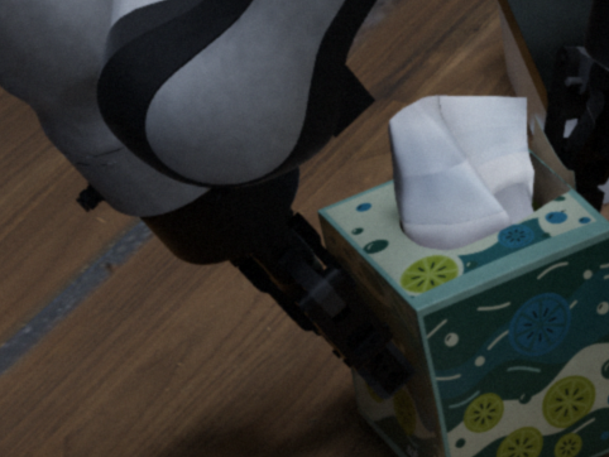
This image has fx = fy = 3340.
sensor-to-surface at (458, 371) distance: 5.3 feet
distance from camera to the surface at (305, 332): 5.9 feet
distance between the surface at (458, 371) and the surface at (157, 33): 1.1 feet
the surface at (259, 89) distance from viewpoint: 4.4 feet
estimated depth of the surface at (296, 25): 4.4 feet
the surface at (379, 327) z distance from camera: 5.1 feet
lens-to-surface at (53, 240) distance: 6.3 feet
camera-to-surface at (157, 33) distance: 4.4 feet
